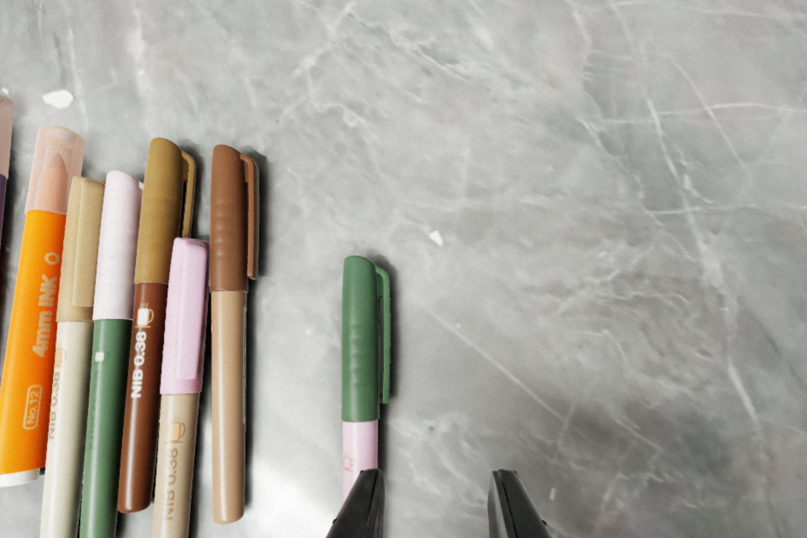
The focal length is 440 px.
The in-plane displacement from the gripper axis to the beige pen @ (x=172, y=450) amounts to 9 cm left and 4 cm down.
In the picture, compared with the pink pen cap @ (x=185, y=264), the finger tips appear lower.
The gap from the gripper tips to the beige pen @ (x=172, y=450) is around 11 cm.
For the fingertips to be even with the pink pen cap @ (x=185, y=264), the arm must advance 8 cm.
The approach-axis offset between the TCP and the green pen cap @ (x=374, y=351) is 6 cm.
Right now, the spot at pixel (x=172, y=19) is 23 cm from the gripper tips.
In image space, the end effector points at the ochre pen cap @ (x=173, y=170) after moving up.
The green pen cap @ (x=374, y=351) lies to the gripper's left.
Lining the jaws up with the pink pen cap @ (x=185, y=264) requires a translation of 9 cm left and 2 cm up.
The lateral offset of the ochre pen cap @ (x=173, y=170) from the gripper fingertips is 10 cm left.
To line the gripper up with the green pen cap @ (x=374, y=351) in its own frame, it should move 2 cm left and 1 cm down.
